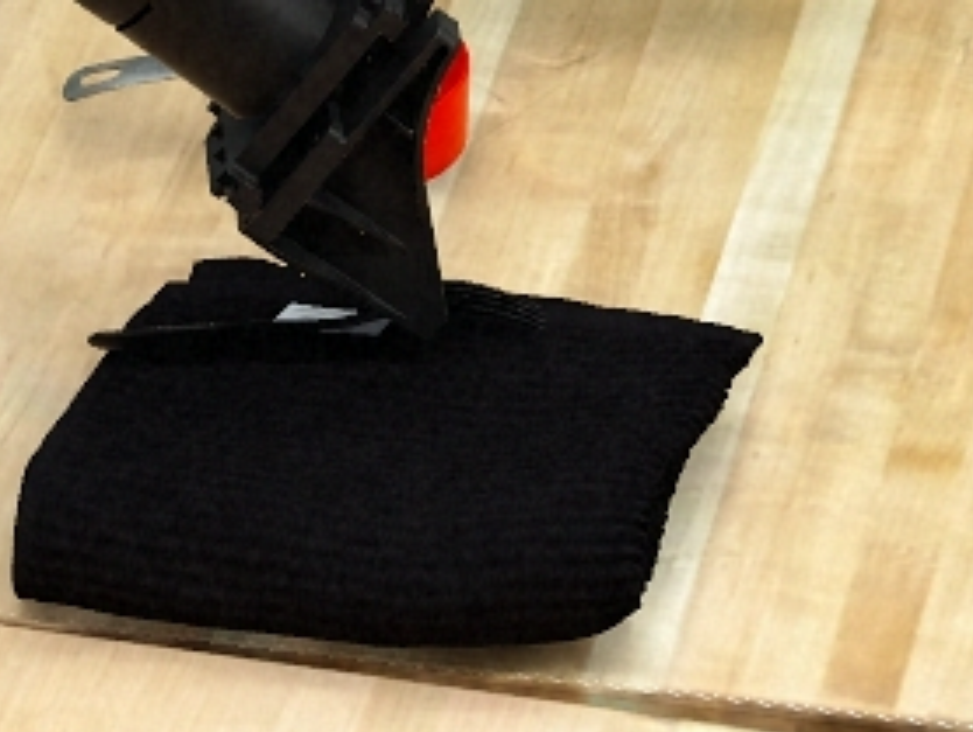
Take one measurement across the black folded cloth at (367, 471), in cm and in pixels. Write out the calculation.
Physical size ≈ 22.3 cm
Edges: (25, 471), (682, 471)
Apparent size = 682 − 25 = 657 px
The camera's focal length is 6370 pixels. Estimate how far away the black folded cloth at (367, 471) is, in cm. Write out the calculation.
Distance = focal length × physical size / apparent size = 6370 × 22.3 / 657 = 216.2 cm
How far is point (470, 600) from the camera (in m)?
2.116
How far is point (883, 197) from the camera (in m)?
2.328
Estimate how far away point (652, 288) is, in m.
2.298
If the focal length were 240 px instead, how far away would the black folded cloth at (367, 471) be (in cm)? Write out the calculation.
Distance = focal length × physical size / apparent size = 240 × 22.3 / 657 = 8.1 cm
